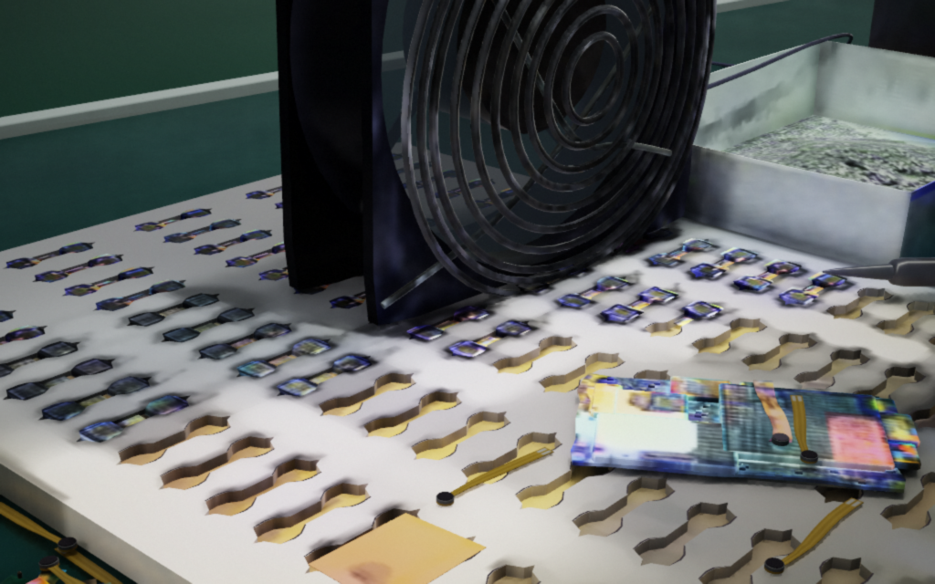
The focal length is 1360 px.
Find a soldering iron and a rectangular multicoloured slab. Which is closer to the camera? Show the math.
Soldering iron: at (909, 267), depth ~ 38.3 cm
Rectangular multicoloured slab: at (747, 446), depth ~ 29.9 cm
Depths: 29.9 < 38.3
Closer to the camera: rectangular multicoloured slab
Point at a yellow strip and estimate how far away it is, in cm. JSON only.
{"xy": [825, 525], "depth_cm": 27.6}
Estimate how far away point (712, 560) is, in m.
0.264
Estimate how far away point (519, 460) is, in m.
0.298
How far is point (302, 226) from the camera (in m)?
0.379
